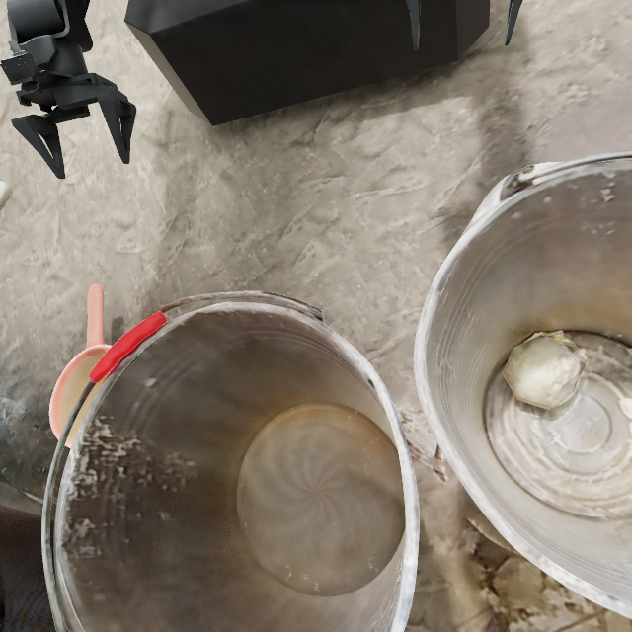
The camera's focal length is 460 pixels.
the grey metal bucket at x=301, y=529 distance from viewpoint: 59.5 cm
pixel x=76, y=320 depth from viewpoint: 91.4 cm
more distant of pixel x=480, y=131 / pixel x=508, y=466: pixel x=480, y=131
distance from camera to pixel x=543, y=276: 50.5 cm
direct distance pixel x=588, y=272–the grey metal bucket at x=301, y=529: 46.2 cm
